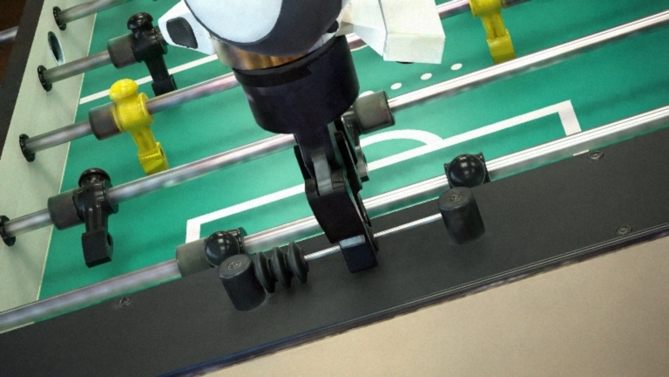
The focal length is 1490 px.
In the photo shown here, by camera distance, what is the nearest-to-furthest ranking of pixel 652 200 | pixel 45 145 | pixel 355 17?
pixel 355 17
pixel 652 200
pixel 45 145

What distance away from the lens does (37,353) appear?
3.685ft

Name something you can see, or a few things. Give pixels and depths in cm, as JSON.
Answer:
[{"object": "foosball rod", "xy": [205, 247], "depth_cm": 120.0}, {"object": "midfield rod", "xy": [148, 43], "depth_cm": 160.4}, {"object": "score counter", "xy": [466, 222], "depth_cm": 104.5}, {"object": "black disc", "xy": [300, 269], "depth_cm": 105.9}, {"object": "attack rod", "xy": [106, 123], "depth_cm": 148.3}, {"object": "defence rod", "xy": [67, 209], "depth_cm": 136.0}]

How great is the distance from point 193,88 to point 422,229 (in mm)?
459

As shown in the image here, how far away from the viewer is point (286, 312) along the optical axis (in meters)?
1.061

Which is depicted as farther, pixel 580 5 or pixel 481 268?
pixel 580 5

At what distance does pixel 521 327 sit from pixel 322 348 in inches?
5.46

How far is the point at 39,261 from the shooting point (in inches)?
57.11

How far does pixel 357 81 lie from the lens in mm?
991

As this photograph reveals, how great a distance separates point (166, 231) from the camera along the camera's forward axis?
1.436m

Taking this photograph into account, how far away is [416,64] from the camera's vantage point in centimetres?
154.3

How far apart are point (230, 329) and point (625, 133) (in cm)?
35.4

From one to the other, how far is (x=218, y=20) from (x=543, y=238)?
1.092 ft

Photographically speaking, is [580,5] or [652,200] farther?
[580,5]

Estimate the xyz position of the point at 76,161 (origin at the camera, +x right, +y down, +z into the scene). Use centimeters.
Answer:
(-28.0, -2.9, 161.8)

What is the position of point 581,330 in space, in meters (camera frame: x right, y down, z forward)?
(0.172, 0.099, 1.039)

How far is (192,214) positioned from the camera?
1447 mm

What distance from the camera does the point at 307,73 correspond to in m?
0.953
